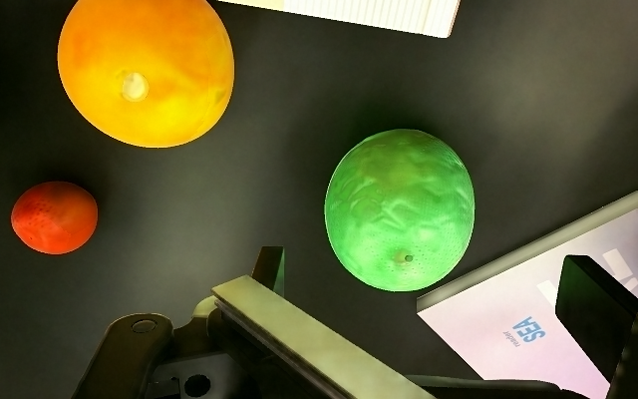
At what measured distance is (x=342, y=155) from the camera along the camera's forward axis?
28.0 cm

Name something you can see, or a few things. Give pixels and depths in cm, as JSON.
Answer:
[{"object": "green fruit", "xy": [385, 235], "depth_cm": 22.3}, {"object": "small red fruit", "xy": [60, 222], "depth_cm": 27.4}, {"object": "orange", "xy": [157, 55], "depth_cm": 19.6}]

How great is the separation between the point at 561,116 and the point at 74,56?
232 millimetres

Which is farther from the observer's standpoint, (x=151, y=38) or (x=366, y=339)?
(x=366, y=339)

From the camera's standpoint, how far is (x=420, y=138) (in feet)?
0.783

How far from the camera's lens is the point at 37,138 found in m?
0.285

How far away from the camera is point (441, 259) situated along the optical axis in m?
0.232

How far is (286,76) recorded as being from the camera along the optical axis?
253 millimetres

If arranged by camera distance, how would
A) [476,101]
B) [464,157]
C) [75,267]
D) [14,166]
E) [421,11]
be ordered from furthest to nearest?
[75,267] > [14,166] > [464,157] > [476,101] > [421,11]

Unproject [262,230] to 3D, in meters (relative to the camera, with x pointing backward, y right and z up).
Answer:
(-0.319, -0.036, -0.020)

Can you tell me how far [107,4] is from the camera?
19.6 centimetres

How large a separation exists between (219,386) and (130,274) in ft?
0.876

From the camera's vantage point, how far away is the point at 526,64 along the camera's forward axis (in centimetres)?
24.2

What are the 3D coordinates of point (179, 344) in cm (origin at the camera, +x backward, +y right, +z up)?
(-10.9, -3.1, -3.2)

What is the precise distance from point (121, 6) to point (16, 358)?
1.189ft

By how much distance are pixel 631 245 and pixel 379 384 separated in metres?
0.275

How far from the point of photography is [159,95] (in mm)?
203

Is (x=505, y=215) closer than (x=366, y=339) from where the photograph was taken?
Yes
